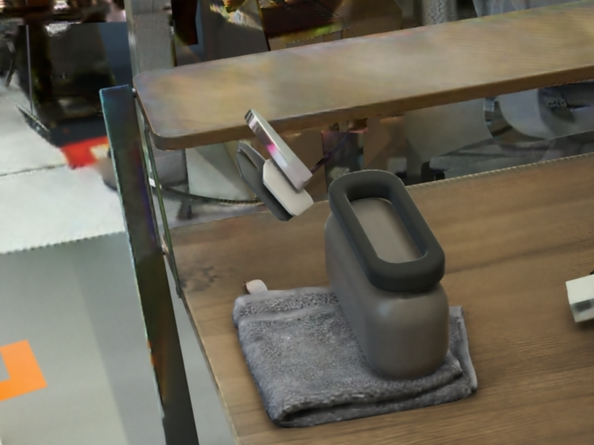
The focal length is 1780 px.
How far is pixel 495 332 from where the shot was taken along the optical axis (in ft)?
5.138

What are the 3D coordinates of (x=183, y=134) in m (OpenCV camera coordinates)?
(-0.105, -0.081, 1.638)

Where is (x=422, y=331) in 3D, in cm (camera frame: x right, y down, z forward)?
(10.2, 8.8, 144.5)

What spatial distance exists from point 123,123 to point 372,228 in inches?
12.91

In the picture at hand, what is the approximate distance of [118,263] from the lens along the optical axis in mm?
2999

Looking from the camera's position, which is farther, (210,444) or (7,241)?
(7,241)

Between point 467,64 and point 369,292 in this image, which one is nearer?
point 369,292

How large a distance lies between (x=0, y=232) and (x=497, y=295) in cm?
164.6

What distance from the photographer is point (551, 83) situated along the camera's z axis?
5.601 feet

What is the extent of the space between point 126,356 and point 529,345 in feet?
4.319

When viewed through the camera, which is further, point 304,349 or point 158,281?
point 158,281

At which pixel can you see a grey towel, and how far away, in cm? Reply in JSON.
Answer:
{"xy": [301, 356], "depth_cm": 152.2}

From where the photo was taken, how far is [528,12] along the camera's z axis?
182.3 cm

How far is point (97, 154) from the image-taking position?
332.0 centimetres

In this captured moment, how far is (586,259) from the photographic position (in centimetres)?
165.7

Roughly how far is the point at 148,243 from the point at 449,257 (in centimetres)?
29.1

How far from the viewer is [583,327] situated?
1565 mm

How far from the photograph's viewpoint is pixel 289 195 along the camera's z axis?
1.557 meters
